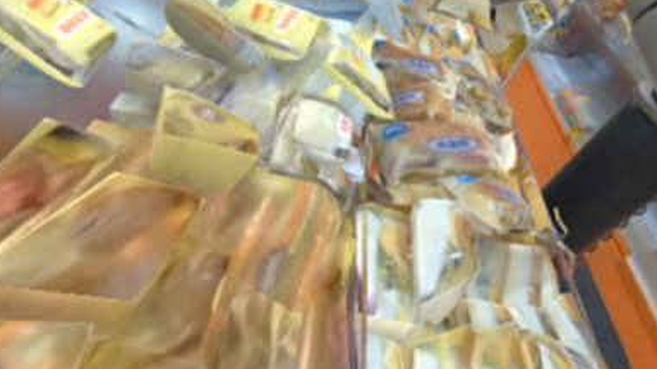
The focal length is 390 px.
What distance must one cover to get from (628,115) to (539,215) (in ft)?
1.107

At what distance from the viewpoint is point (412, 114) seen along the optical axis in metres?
0.478

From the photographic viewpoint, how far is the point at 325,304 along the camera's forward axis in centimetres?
30.8

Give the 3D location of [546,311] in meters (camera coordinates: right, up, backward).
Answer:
(0.247, -0.135, -0.464)

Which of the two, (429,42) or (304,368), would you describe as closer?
(304,368)

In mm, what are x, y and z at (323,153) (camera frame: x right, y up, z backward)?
(-2, 31, -346)

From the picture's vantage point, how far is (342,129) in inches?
14.36

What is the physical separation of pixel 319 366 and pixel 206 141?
0.161 m

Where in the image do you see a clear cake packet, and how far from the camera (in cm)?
(424, 141), 44.5 cm

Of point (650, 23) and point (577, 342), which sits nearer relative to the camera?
point (650, 23)

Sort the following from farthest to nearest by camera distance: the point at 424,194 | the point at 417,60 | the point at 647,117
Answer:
the point at 647,117, the point at 417,60, the point at 424,194

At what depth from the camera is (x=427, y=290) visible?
34.5 cm

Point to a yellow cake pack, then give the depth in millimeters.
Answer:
[275,30], 354 millimeters

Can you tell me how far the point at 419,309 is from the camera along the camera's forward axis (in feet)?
1.154

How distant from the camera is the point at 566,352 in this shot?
0.383 m

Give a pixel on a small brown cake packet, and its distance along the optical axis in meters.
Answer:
[256,318], 0.288 meters

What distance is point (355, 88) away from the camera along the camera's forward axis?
1.313 ft

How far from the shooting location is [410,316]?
345mm

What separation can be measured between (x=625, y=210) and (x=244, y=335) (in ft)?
2.590

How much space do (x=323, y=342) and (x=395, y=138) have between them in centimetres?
24.1
